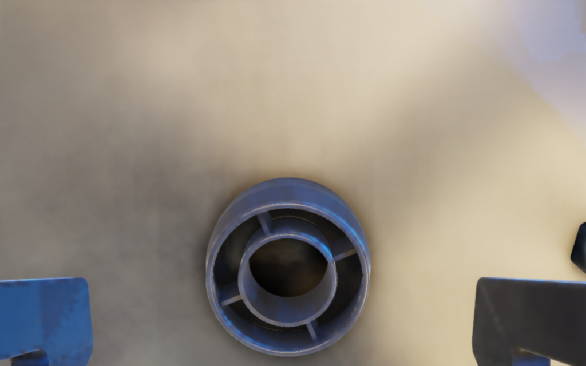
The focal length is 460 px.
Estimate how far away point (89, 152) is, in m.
0.126
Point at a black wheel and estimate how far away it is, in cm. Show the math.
Position in the image: (283, 319)
Opposite edges: (288, 177), (288, 356)
Span in pixels = 356 − 177 = 179 px
Physical span ≈ 4.4 cm
Distance from the camera = focal length × physical span / span in pixels = 460 × 4.4 / 179 = 11.3 cm
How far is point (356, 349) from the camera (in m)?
0.137
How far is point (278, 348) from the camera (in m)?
0.113
